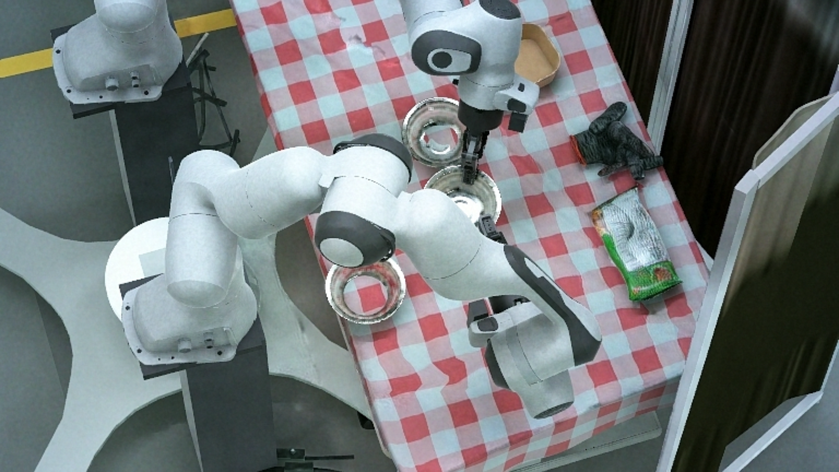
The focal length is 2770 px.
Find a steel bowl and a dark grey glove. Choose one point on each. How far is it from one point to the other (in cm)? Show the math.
Steel bowl: pixel (396, 287), depth ~ 463.3 cm
Dark grey glove: pixel (626, 149), depth ~ 474.8 cm
Offset in the image plane ~ 45.8 cm
Depth offset = 474.8 - 463.3 = 11.5 cm
Total distance = sqrt(offset in the image plane**2 + depth offset**2) = sqrt(45.8**2 + 11.5**2) = 47.2 cm
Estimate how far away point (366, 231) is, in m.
4.041
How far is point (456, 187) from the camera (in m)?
4.635
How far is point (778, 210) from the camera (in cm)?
403.0
